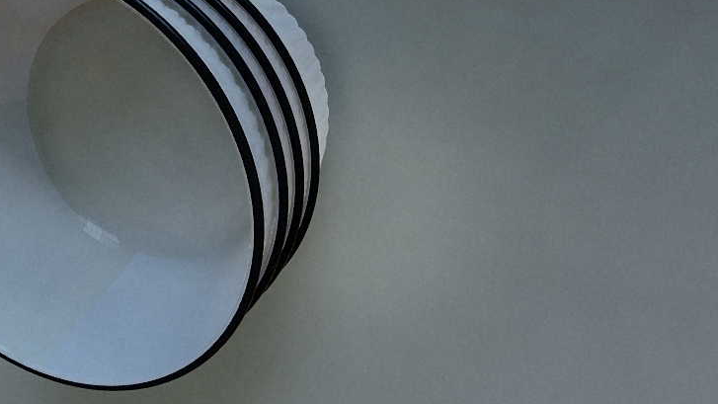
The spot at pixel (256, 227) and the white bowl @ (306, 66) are seven centimetres apart.
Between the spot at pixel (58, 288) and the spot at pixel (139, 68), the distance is seven centimetres.
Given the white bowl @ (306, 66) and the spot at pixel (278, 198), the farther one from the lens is the white bowl @ (306, 66).
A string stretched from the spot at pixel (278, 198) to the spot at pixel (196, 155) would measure five centimetres.
